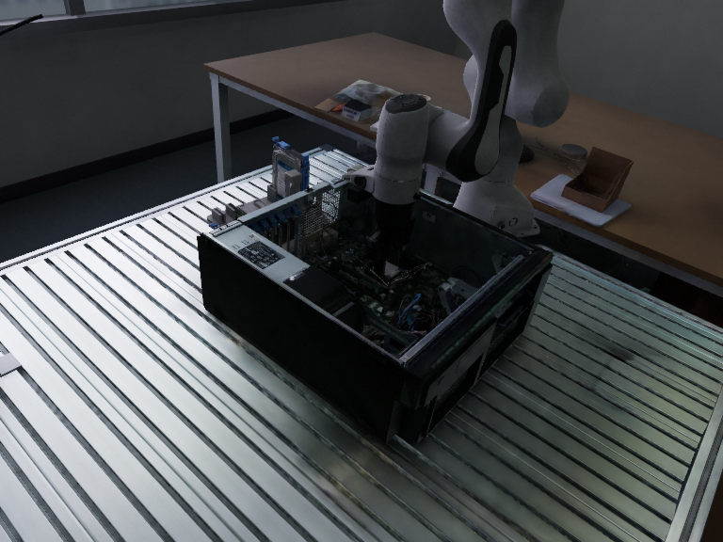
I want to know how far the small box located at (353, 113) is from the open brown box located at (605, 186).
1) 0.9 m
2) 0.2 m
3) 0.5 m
1) 0.9 m
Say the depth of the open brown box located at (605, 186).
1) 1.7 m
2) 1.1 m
1) 1.7 m
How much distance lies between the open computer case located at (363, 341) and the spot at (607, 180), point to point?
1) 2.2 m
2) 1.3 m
2) 1.3 m
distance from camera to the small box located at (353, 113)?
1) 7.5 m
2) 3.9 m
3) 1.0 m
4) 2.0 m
4) 2.0 m
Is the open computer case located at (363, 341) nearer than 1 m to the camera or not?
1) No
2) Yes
2) Yes
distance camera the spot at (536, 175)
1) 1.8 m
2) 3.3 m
1) 1.8 m
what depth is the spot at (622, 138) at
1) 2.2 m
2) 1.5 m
1) 2.2 m
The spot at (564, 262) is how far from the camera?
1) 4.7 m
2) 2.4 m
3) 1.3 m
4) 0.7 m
3) 1.3 m
